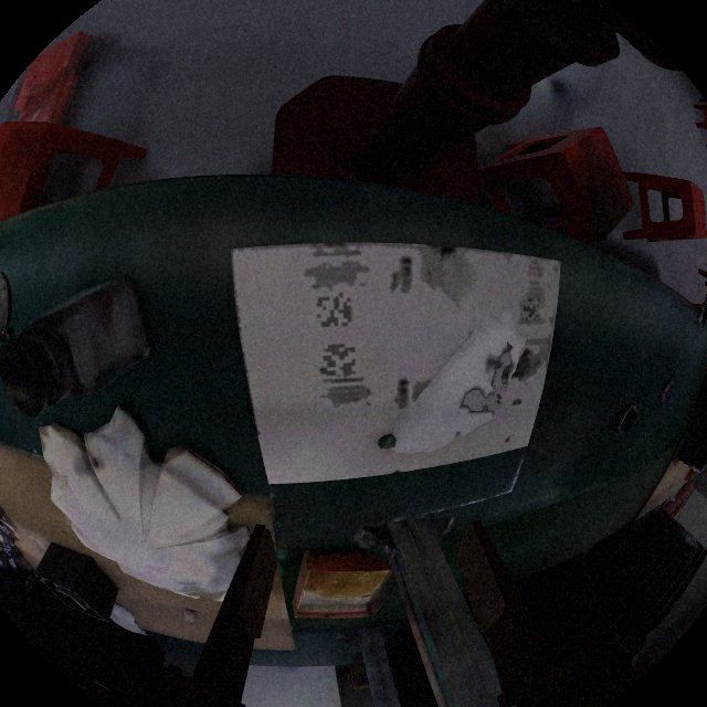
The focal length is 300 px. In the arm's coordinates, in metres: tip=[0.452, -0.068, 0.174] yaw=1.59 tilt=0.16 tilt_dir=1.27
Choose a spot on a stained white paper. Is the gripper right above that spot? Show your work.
Stained white paper: at (356, 367)
Going straight down, the gripper lands at: (334, 401)
Error right in the picture ≈ 0.016 m
Error up in the picture ≈ 0.026 m
Picture right, in the arm's axes = (cos(yaw), sin(yaw)) = (cos(1.59), sin(1.59)) = (-0.019, 1.000)
Picture up, in the arm's axes = (-sin(yaw), cos(yaw)) = (-1.000, -0.019)
Move = error right × picture right + error up × picture up = 0.016 × (-0.019, 1.000) + 0.026 × (-1.000, -0.019) = (-0.026, 0.016) m
Goal = tip + move = (0.452, -0.068) + (-0.026, 0.016) = (0.426, -0.052) m
Length of the move = √((-0.026)² + 0.016²) = 0.031 m
Lined up (within 0.02 m)? 0.031 ≥ 0.02, so no
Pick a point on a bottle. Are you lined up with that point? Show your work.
Bottle: at (122, 341)
Going straight down, the gripper lands at: (334, 401)
Error right in the picture ≈ -0.142 m
Error up in the picture ≈ 0.063 m
Picture right, in the arm's axes = (cos(yaw), sin(yaw)) = (cos(1.59), sin(1.59)) = (-0.019, 1.000)
Picture up, in the arm's axes = (-sin(yaw), cos(yaw)) = (-1.000, -0.019)
Move = error right × picture right + error up × picture up = -0.142 × (-0.019, 1.000) + 0.063 × (-1.000, -0.019) = (-0.060, -0.143) m
Goal = tip + move = (0.452, -0.068) + (-0.060, -0.143) = (0.392, -0.211) m
Length of the move = √((-0.060)² + (-0.143)²) = 0.155 m
Lined up (within 0.02 m)? 0.155 ≥ 0.02, so no
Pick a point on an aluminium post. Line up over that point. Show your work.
Aluminium post: at (439, 613)
Going straight down, the gripper lands at: (334, 401)
Error right in the picture ≈ 0.069 m
Error up in the picture ≈ -0.156 m
Picture right, in the arm's axes = (cos(yaw), sin(yaw)) = (cos(1.59), sin(1.59)) = (-0.019, 1.000)
Picture up, in the arm's axes = (-sin(yaw), cos(yaw)) = (-1.000, -0.019)
Move = error right × picture right + error up × picture up = 0.069 × (-0.019, 1.000) + (-0.156) × (-1.000, -0.019) = (0.155, 0.072) m
Goal = tip + move = (0.452, -0.068) + (0.155, 0.072) = (0.607, 0.004) m
Length of the move = √(0.155² + 0.072²) = 0.171 m
Lined up already (within 0.02 m)? 0.171 ≥ 0.02, so no
